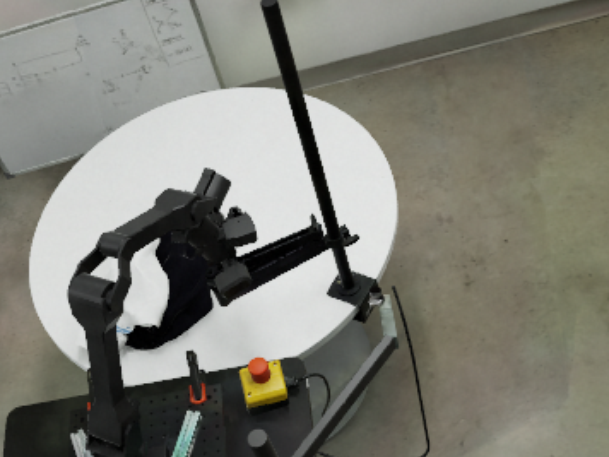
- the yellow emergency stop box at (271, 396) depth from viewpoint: 5.5 ft
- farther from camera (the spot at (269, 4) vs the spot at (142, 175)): the spot at (142, 175)
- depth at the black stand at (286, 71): 5.0 ft
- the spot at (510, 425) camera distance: 8.2 ft
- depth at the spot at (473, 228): 9.6 ft
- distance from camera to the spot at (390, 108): 10.9 ft
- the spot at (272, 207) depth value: 7.2 ft
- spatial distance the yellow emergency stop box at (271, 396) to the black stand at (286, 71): 1.9 ft
